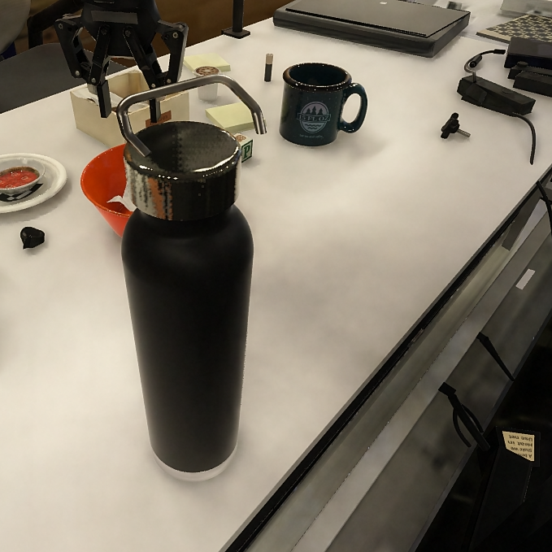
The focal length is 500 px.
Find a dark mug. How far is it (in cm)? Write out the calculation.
Position in the image: (303, 104)
Opposite edges: (282, 102), (367, 107)
Size in the image = √((367 - 282)² + (107 - 102)²) = 85 px
Real size ≈ 13.1 cm
Depth = focal length · real size / size in the image = 500 · 13.1 / 85 = 77.1 cm
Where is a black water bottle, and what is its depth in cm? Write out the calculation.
Position in the image: (181, 399)
Opposite edges: (135, 345), (246, 341)
Size in the image = √((246 - 135)² + (345 - 341)²) = 111 px
Real size ≈ 6.8 cm
Depth = focal length · real size / size in the image = 500 · 6.8 / 111 = 30.6 cm
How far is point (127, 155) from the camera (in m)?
0.225
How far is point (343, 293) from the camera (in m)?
0.553
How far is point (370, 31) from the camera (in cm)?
110.6
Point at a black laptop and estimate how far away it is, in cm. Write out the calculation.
Position in the image: (425, 27)
Opposite edges: (280, 7), (456, 35)
Size in the image = √((456 - 280)² + (35 - 7)²) = 178 px
Real size ≈ 41.3 cm
Depth = focal length · real size / size in the image = 500 · 41.3 / 178 = 116.0 cm
